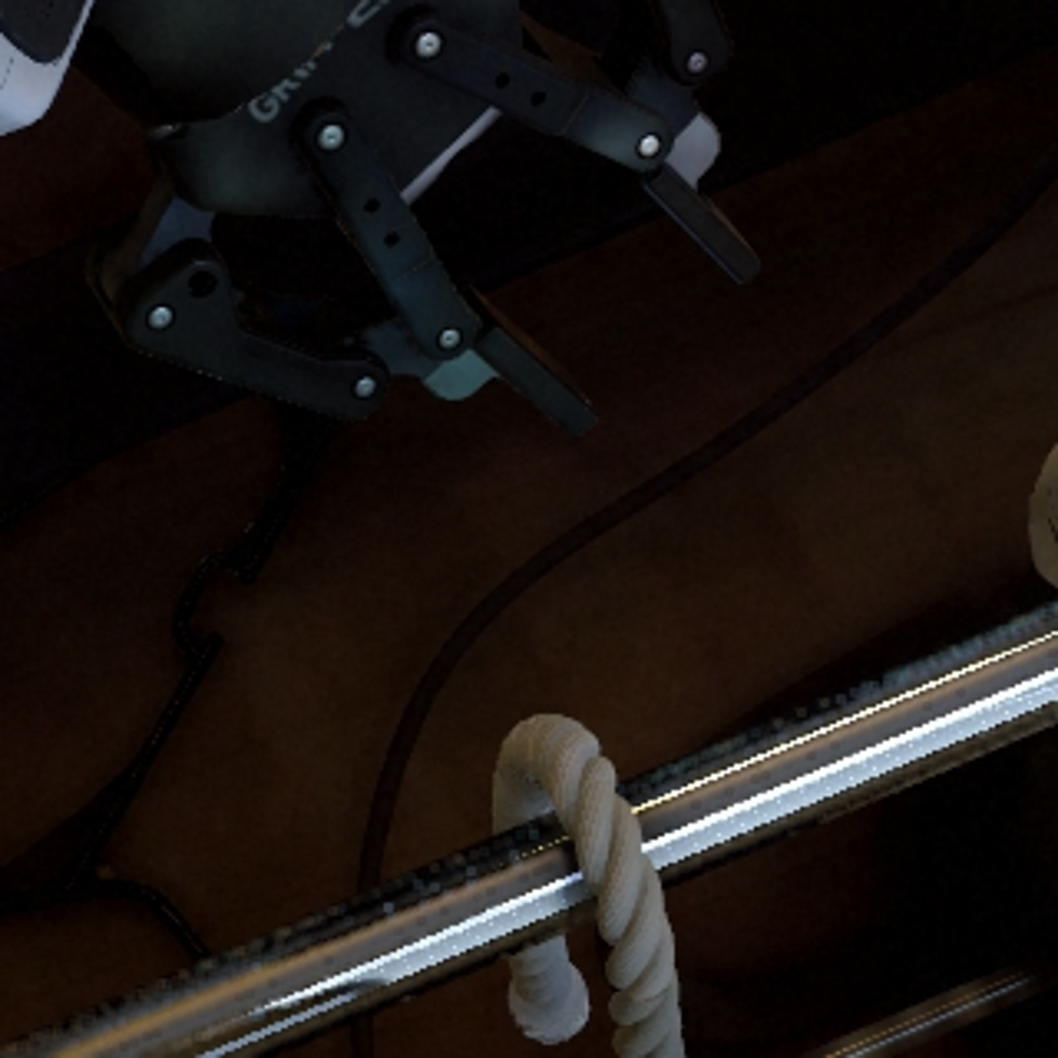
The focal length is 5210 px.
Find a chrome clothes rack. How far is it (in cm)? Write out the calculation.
Location: (963, 722)
Endpoints: (858, 681), (902, 786)
Span in pixels = sqrt((902 - 858)^2 + (786 - 681)^2) = 114 px
True span: about 2.1 cm
Depth = focal length * true span / span in pixels = 5210 * 2.1 / 114 = 96.0 cm
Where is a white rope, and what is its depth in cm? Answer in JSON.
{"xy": [610, 854], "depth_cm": 92.8}
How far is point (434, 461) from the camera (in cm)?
191.5
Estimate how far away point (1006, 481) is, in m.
1.910
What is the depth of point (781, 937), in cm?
183.7
